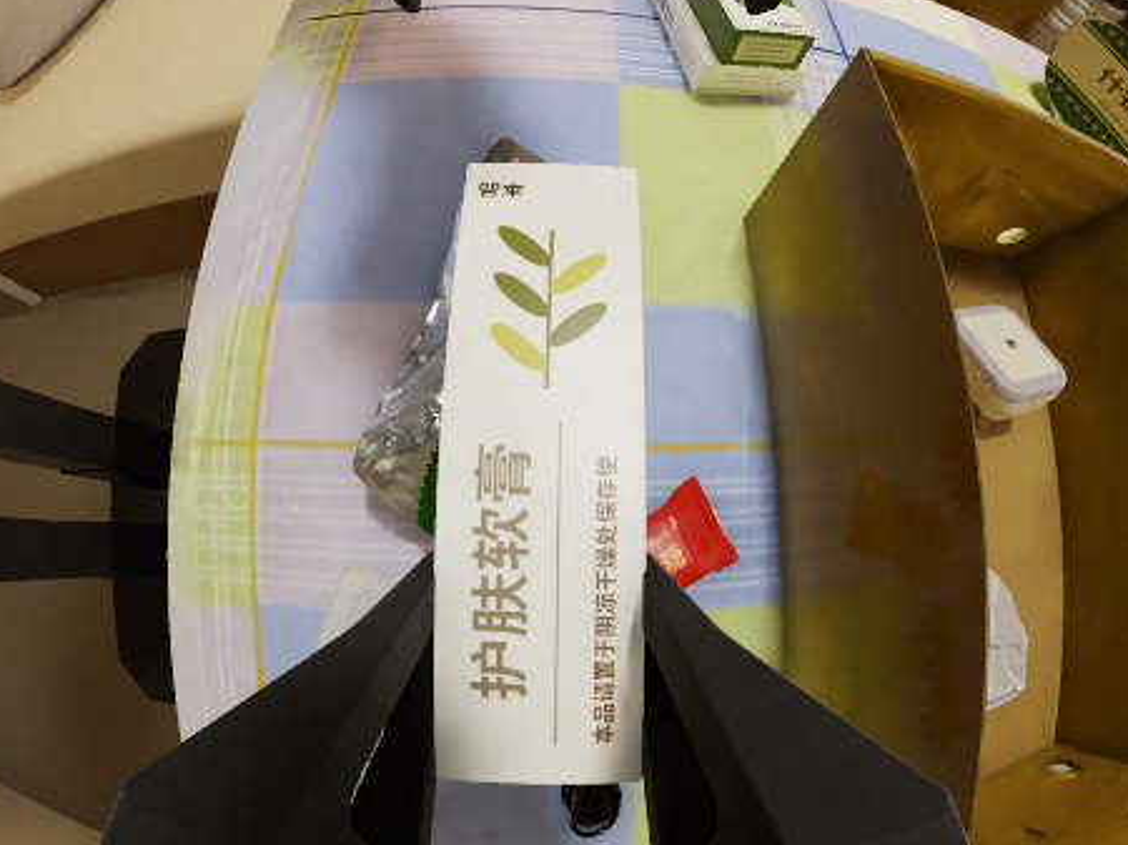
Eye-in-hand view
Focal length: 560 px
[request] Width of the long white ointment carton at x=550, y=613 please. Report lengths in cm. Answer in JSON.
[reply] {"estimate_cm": 3.7}
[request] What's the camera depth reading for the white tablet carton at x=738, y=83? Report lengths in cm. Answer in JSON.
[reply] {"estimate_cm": 27.9}
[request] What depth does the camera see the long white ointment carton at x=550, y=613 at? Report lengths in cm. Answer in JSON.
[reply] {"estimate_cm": 9.4}
